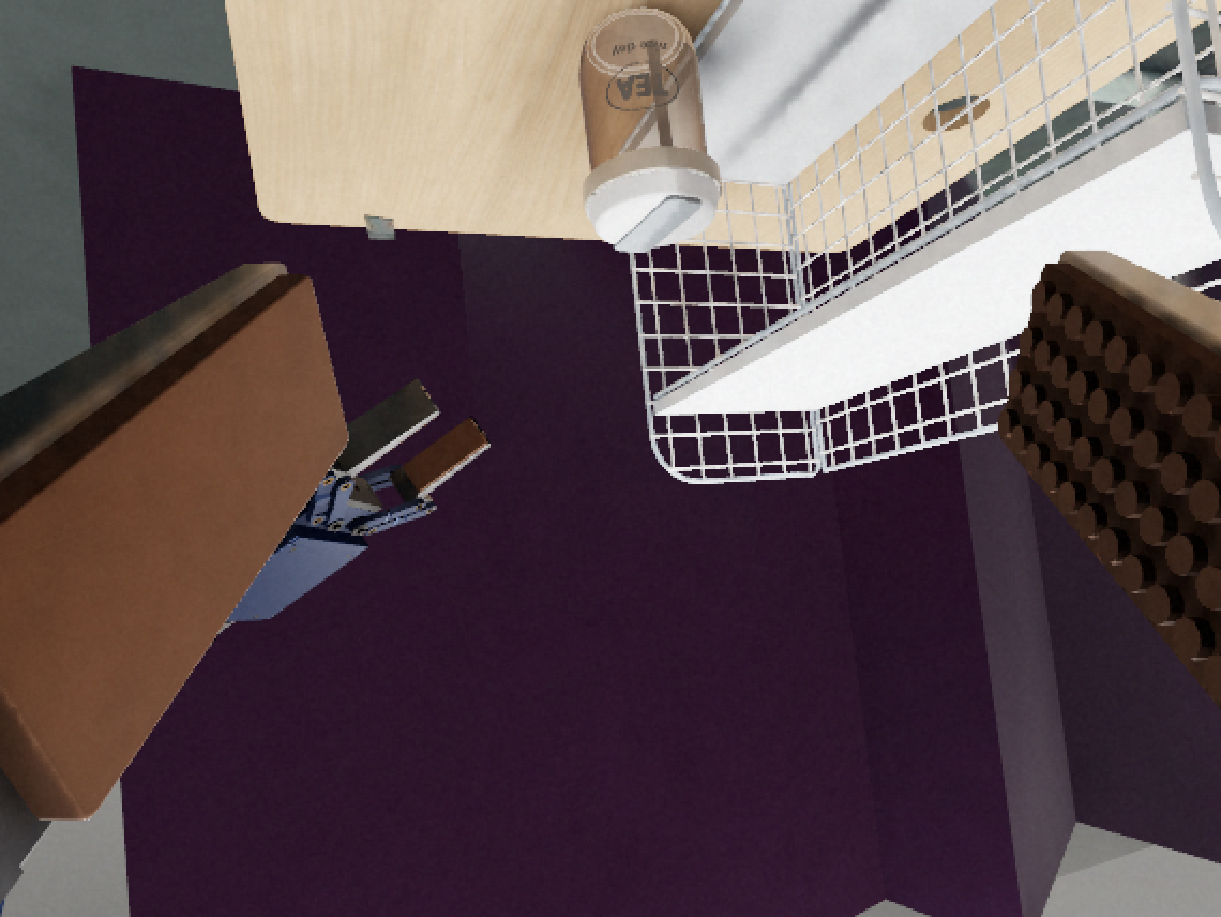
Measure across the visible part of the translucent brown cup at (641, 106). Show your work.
True span ≈ 6.9 cm
Opposite edges: (583, 114), (702, 99)
Span in pixels = √((702 − 583)² + (114 − 99)²) = 120 px
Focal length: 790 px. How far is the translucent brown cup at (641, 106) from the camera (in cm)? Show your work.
Depth = focal length × true span / span in pixels = 790 × 6.9 / 120 = 45.4 cm
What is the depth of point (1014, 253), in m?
0.32
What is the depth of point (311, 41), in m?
0.44
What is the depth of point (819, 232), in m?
0.79
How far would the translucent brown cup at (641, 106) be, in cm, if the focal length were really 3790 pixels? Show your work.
Depth = focal length × true span / span in pixels = 3790 × 6.9 / 120 = 217.9 cm
